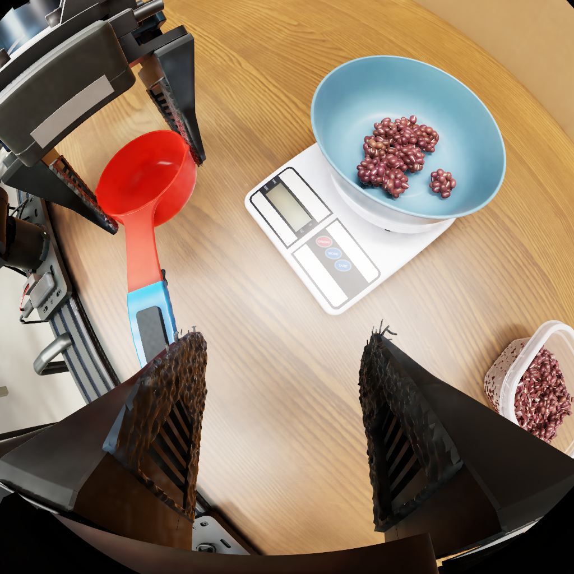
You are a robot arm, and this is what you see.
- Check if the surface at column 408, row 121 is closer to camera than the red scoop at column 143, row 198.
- no
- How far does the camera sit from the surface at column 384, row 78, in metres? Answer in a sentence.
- Seen from the camera, the surface at column 384, row 78 lies at a depth of 0.221 metres.
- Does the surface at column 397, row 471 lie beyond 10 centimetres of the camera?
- no
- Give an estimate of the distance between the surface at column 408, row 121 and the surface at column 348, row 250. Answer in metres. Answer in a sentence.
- A straight line from the surface at column 408, row 121 to the surface at column 348, row 250 would be 0.145 metres long.
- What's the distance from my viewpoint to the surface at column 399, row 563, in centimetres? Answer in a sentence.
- The camera sees the surface at column 399, row 563 at a depth of 2.1 centimetres.
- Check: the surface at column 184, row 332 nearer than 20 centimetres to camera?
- no
